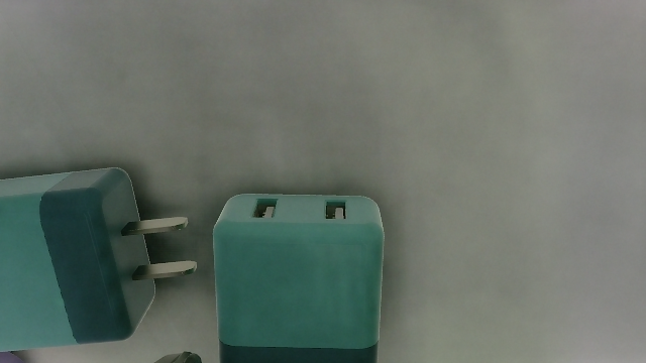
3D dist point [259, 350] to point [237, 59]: 0.074 m
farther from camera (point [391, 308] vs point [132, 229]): Point [391, 308]
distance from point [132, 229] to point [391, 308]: 0.077 m
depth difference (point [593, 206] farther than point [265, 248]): 0.024 m
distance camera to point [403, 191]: 0.161 m
